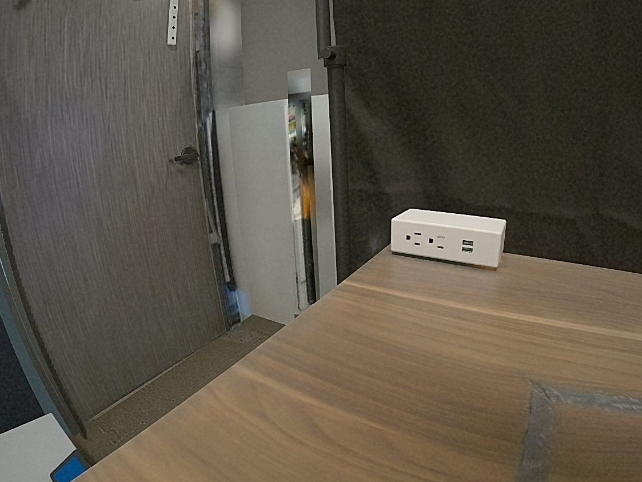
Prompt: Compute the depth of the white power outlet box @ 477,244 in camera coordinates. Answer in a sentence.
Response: The estimated depth of the white power outlet box @ 477,244 from the camera is 387 mm.

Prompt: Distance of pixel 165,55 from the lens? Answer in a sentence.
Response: The range from the camera to pixel 165,55 is 1293 mm.

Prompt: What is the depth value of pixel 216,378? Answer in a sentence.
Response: In this image, the depth of pixel 216,378 is roughly 238 mm.

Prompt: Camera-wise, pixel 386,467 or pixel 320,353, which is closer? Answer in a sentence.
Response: The nearer to the camera, of pixel 386,467 and pixel 320,353, is pixel 386,467.

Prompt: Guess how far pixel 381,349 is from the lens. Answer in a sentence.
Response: In camera coordinates, pixel 381,349 has a depth of 265 mm.

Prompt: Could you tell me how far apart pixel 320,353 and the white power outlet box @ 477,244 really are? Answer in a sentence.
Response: distance from pixel 320,353 to the white power outlet box @ 477,244 is roughly 236 mm

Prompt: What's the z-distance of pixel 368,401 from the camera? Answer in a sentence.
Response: The range from the camera to pixel 368,401 is 211 mm.

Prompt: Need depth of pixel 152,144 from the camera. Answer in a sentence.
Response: Along the camera's viewing axis, pixel 152,144 is 1339 mm out.

